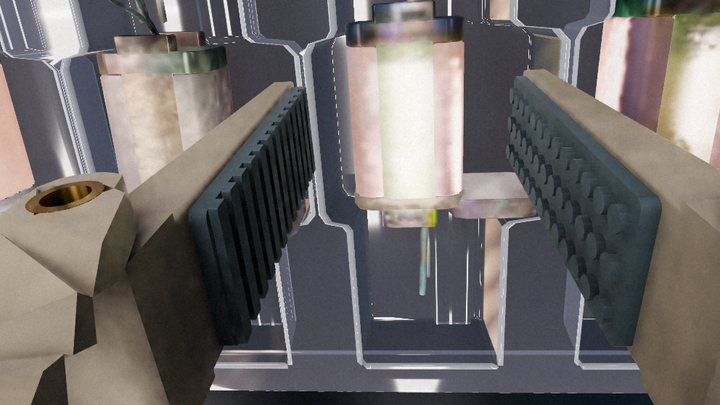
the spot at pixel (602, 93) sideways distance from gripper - 0.044 meters right
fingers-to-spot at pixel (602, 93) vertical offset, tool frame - 0.005 meters up
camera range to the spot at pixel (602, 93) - 0.106 meters
